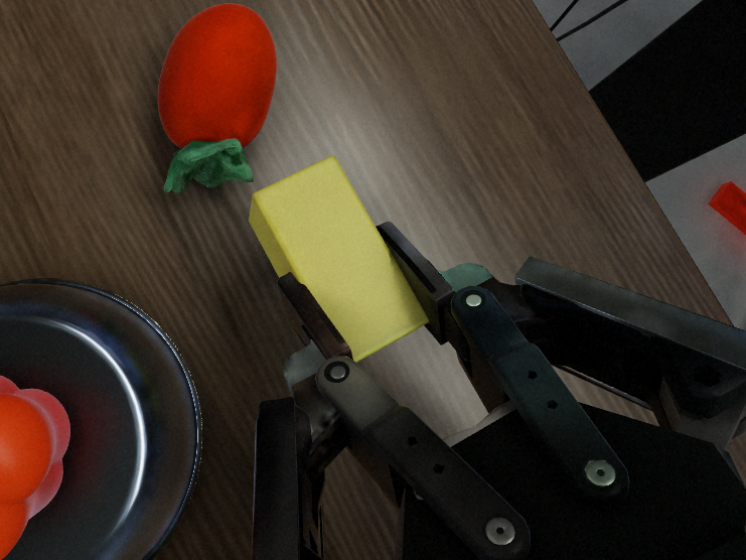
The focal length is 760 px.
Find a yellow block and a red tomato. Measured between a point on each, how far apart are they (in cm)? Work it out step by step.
Yellow block: at (290, 220), depth ~ 23.1 cm
Red tomato: at (225, 47), depth ~ 26.4 cm
Offset in the image plane ~ 6.5 cm
Depth offset = 26.4 - 23.1 = 3.3 cm
Straight-line distance = sqrt(offset in the image plane**2 + depth offset**2) = sqrt(6.5**2 + 3.3**2) = 7.3 cm
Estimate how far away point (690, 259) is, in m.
0.316
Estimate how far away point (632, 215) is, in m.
0.317
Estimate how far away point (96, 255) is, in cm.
29.2
